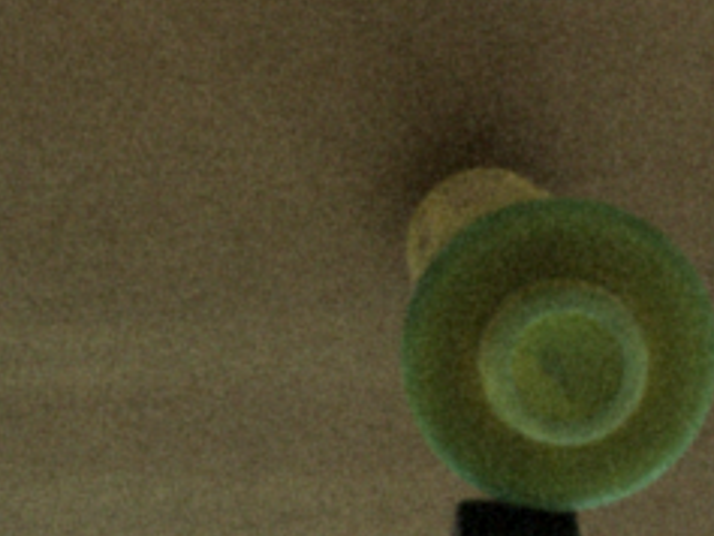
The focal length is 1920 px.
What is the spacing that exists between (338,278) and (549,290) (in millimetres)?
123

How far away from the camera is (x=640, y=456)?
4.46 inches

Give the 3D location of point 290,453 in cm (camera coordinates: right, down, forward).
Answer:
(-0.8, 2.3, 23.5)

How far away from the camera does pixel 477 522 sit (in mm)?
114

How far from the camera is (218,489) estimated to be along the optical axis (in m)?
0.235

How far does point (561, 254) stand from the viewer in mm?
113

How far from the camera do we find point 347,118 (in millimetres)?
227

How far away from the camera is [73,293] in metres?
0.228

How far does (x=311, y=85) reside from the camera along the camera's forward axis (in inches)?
8.88

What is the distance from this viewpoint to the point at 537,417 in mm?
108

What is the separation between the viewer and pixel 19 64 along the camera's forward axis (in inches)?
8.74

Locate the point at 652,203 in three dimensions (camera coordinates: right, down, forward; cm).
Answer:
(3.5, -0.8, 23.2)

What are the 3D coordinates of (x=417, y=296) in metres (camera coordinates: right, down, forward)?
(0.004, 0.002, 0.113)
